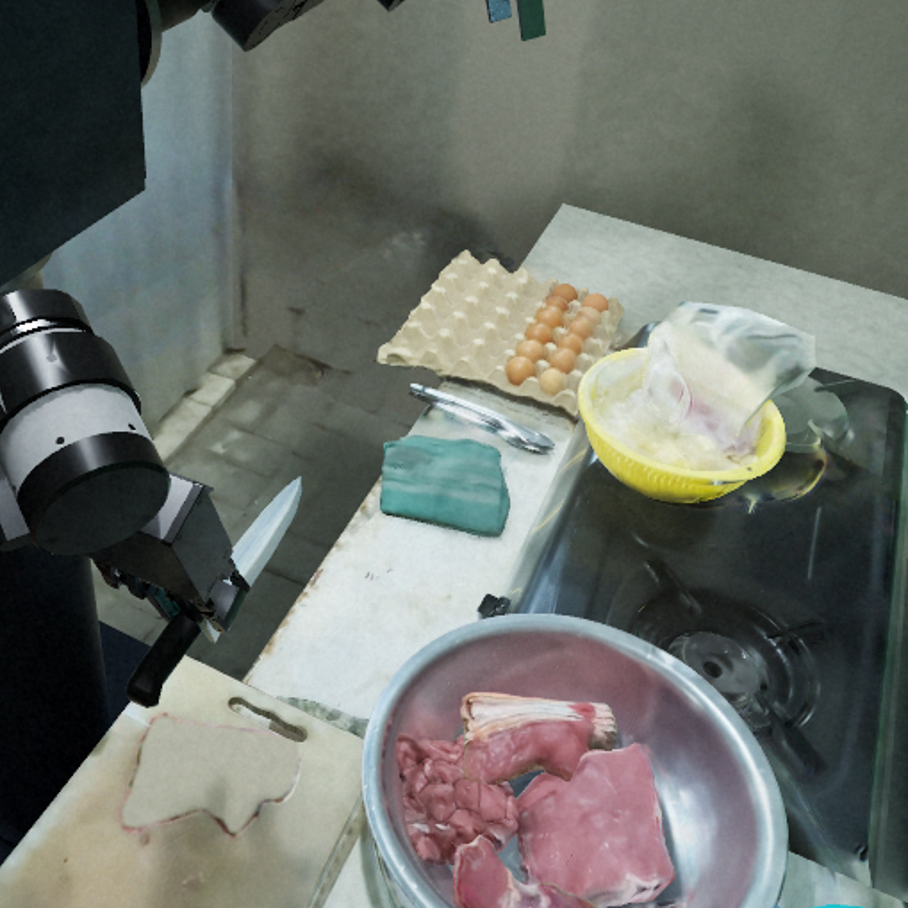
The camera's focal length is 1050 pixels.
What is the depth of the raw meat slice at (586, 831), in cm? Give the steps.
Actual size: about 11.4 cm
Endpoints: (517, 846), (661, 817)
Size in pixels = sqrt((661 - 517)^2 + (846 - 817)^2) = 147 px
Distance = focal length * actual size / size in pixels = 1050 * 11.4 / 147 = 81.4 cm
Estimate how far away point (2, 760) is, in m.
1.202
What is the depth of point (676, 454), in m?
1.096
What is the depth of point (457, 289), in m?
1.668
